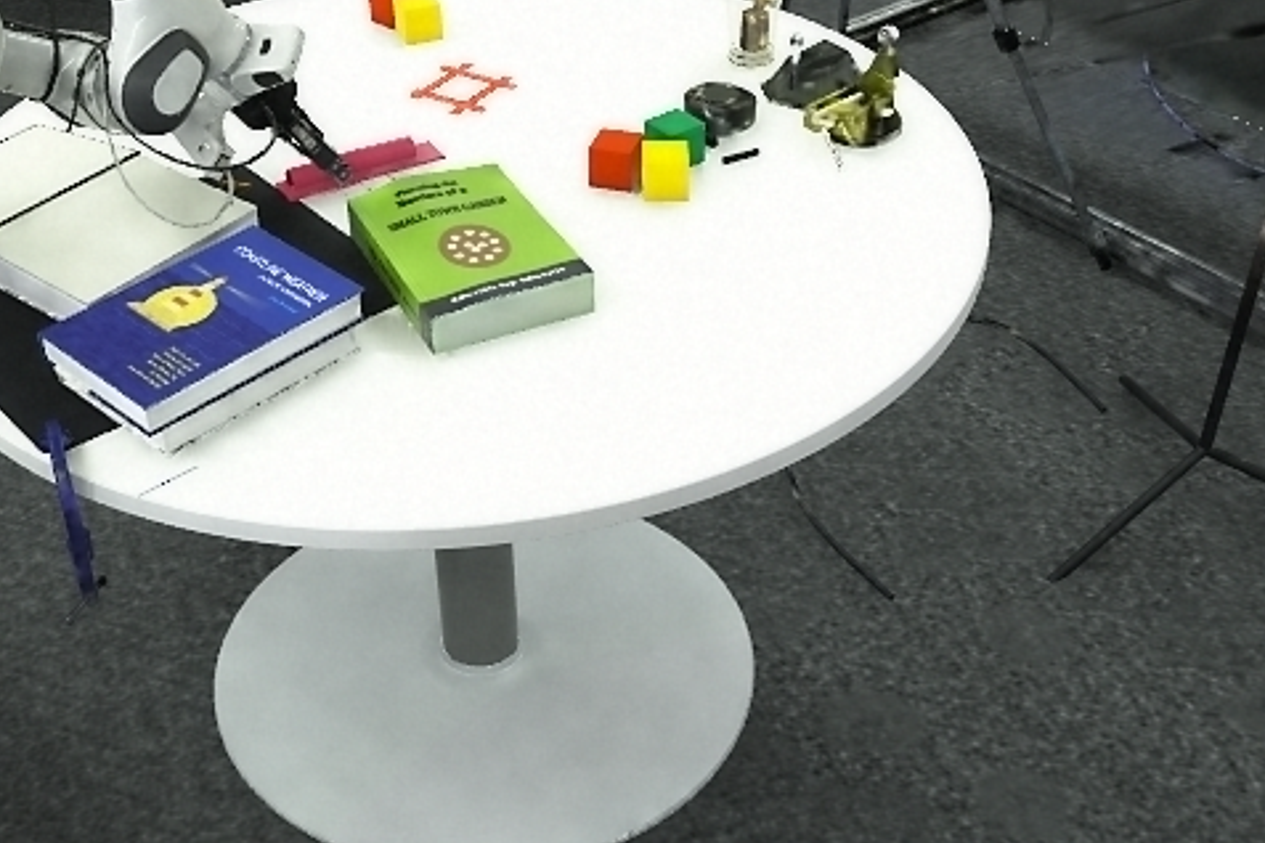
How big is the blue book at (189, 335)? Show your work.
Real span ≈ 26.6 cm
Endpoints: (83, 389), (327, 267)
Span in the image = √((327 − 83)² + (389 − 267)²) = 273 px
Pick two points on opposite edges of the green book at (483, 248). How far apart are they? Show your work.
Real span ≈ 18.6 cm
Endpoints: (379, 276), (553, 230)
Span in the image = √((553 − 379)² + (276 − 230)²) = 180 px
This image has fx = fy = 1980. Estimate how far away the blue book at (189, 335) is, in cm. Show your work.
Distance = focal length × real span ÷ span in the image = 1980 × 26.6 ÷ 273 = 192.9 cm
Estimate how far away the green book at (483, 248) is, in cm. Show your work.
Distance = focal length × real span ÷ span in the image = 1980 × 18.6 ÷ 180 = 204.6 cm
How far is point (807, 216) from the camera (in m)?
2.127
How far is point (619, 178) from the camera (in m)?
2.187
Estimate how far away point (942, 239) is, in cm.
206.9
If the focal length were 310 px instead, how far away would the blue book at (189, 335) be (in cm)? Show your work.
Distance = focal length × real span ÷ span in the image = 310 × 26.6 ÷ 273 = 30.2 cm
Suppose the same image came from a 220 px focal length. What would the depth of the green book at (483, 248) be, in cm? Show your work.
Distance = focal length × real span ÷ span in the image = 220 × 18.6 ÷ 180 = 22.7 cm
